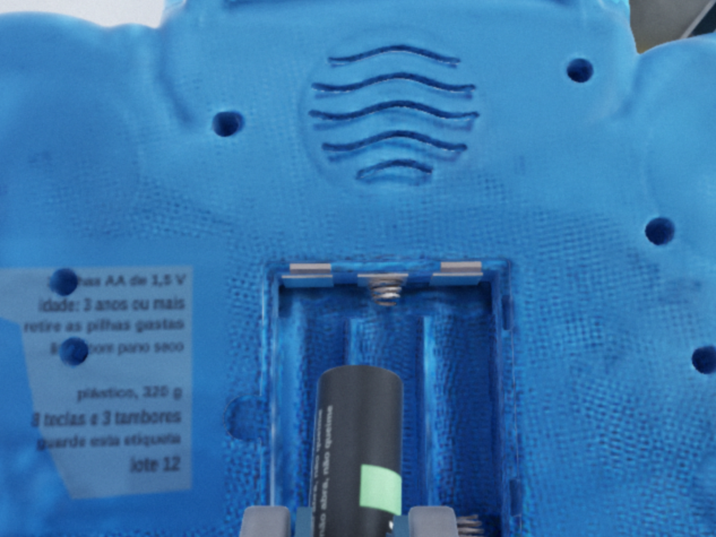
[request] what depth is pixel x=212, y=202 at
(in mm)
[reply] Around 197mm.
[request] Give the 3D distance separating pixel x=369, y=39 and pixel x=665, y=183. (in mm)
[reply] Around 67mm, point to point.
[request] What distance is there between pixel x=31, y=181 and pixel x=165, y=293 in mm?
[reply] It comes to 35mm.
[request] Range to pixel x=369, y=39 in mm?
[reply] Maybe 204mm.
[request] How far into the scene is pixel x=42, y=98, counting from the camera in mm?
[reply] Around 200mm.
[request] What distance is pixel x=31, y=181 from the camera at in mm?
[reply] Roughly 195mm from the viewpoint.
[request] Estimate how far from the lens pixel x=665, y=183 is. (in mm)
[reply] Looks like 197mm.
